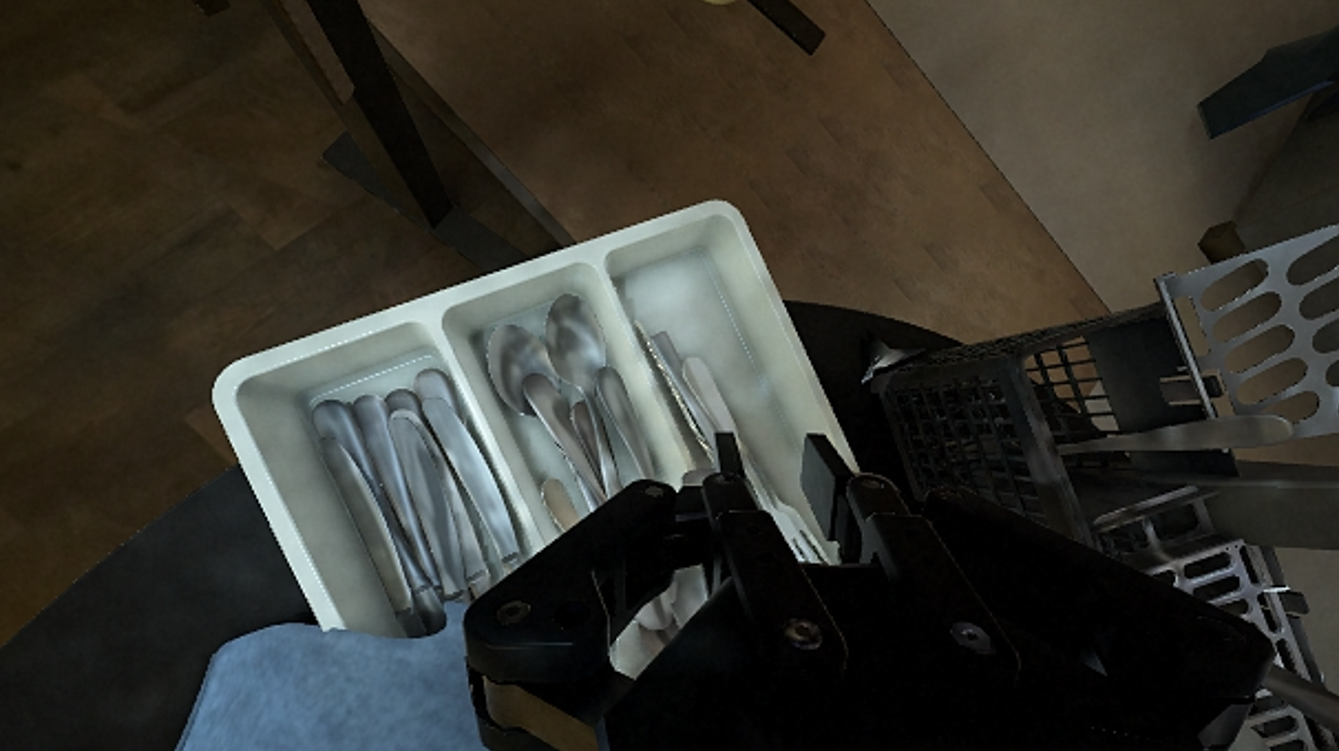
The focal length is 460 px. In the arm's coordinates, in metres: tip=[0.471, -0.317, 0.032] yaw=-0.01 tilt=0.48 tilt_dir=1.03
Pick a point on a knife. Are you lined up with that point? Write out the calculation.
Knife: at (447, 420)
Going straight down, the gripper lands at: (686, 451)
Gap right in the image: about -0.138 m
Gap up in the image: about 0.015 m
Image right, in the arm's axes = (cos(yaw), sin(yaw)) = (cos(-0.01), sin(-0.01)) = (1.000, -0.010)
Image up, in the arm's axes = (-sin(yaw), cos(yaw)) = (0.010, 1.000)
Move = gap right * image right + gap up * image up = -0.138 * (1.000, -0.010) + 0.015 * (0.010, 1.000) = (-0.138, 0.016) m
New position = tip + move = (0.471, -0.317) + (-0.138, 0.016) = (0.333, -0.301) m
Length of the move = sqrt((-0.138)^2 + 0.016^2) = 0.139 m
Lined up (within 0.02 m)? 0.139 >= 0.02, so no
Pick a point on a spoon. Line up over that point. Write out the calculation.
Spoon: at (549, 398)
Going straight down, the gripper lands at: (686, 451)
Gap right in the image: about -0.082 m
Gap up in the image: about 0.030 m
Image right, in the arm's axes = (cos(yaw), sin(yaw)) = (cos(-0.01), sin(-0.01)) = (1.000, -0.010)
Image up, in the arm's axes = (-sin(yaw), cos(yaw)) = (0.010, 1.000)
Move = gap right * image right + gap up * image up = -0.082 * (1.000, -0.010) + 0.030 * (0.010, 1.000) = (-0.082, 0.031) m
New position = tip + move = (0.471, -0.317) + (-0.082, 0.031) = (0.389, -0.286) m
Length of the move = sqrt((-0.082)^2 + 0.031^2) = 0.088 m
Lined up before the move (within 0.02 m)? 0.088 >= 0.02, so no
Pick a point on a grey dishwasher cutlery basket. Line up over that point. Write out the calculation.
Grey dishwasher cutlery basket: at (1262, 502)
Going straight down, the gripper lands at: (686, 451)
Gap right in the image: about 0.245 m
Gap up in the image: about -0.018 m
Image right, in the arm's axes = (cos(yaw), sin(yaw)) = (cos(-0.01), sin(-0.01)) = (1.000, -0.010)
Image up, in the arm's axes = (-sin(yaw), cos(yaw)) = (0.010, 1.000)
Move = gap right * image right + gap up * image up = 0.245 * (1.000, -0.010) + (-0.018) * (0.010, 1.000) = (0.245, -0.020) m
New position = tip + move = (0.471, -0.317) + (0.245, -0.020) = (0.716, -0.337) m
Length of the move = sqrt(0.245^2 + (-0.020)^2) = 0.246 m
Lined up before the move (within 0.02 m)? 0.246 >= 0.02, so no
